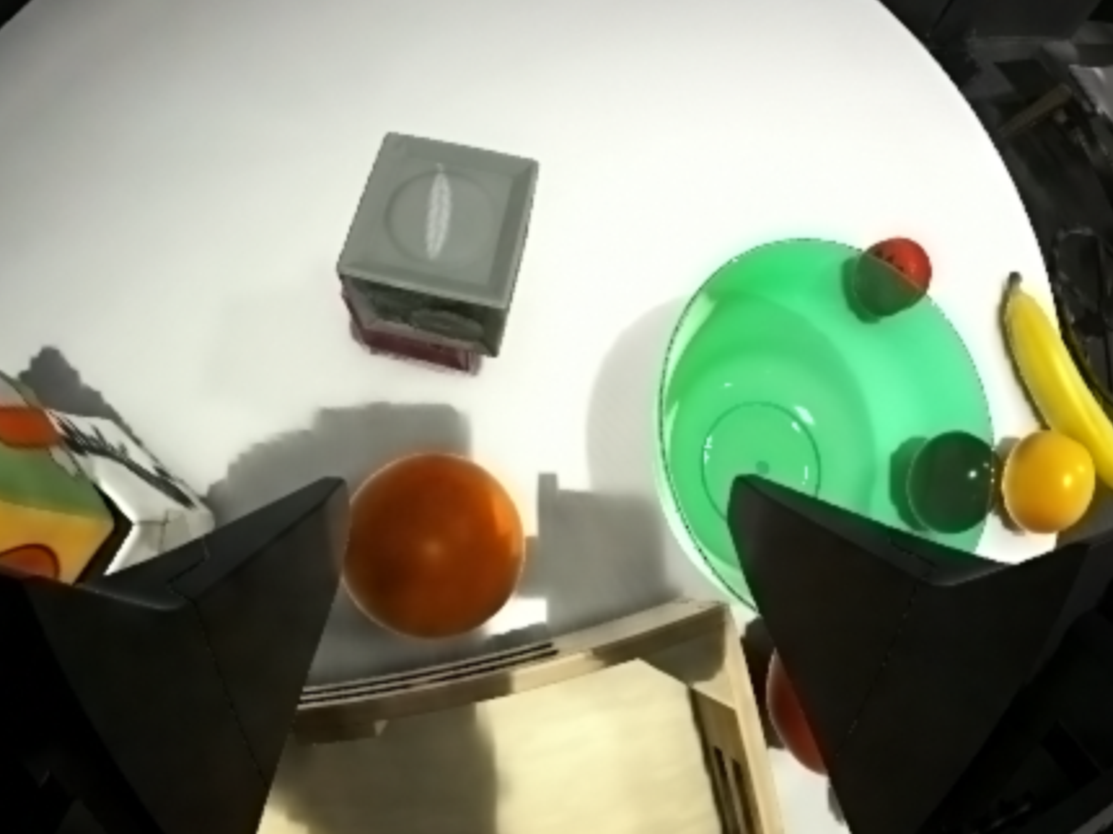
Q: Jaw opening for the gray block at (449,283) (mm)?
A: 55 mm
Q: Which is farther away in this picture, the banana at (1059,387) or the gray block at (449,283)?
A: The banana
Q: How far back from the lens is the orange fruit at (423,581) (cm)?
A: 17.9 cm
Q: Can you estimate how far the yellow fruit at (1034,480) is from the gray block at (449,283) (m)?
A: 0.319 m
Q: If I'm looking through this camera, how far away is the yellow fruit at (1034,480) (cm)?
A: 22.1 cm
